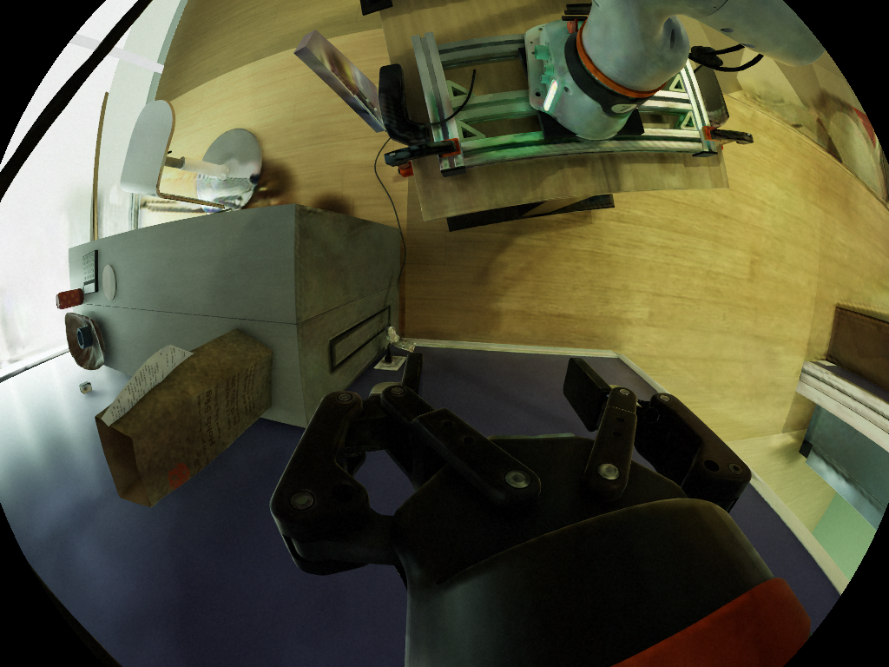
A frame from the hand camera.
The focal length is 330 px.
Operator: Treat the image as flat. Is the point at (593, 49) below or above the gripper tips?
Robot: Above.
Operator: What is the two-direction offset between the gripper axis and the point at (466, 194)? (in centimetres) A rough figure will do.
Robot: 2 centimetres right, then 12 centimetres up.
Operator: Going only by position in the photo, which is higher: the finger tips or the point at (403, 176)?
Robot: The point at (403, 176).
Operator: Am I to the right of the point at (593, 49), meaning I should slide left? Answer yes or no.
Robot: No.
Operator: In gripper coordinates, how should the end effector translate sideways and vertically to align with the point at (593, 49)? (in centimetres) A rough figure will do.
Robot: 13 centimetres right, then 28 centimetres up.
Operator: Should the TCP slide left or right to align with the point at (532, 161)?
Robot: Right.
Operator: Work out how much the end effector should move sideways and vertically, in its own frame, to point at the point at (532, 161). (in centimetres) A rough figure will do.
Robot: 12 centimetres right, then 18 centimetres up.
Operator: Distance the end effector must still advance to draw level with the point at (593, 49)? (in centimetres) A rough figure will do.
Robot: 15 centimetres.
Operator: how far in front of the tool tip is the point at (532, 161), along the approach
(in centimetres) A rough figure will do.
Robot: 37 centimetres.
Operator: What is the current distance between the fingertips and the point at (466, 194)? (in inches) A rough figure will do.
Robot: 16 inches.
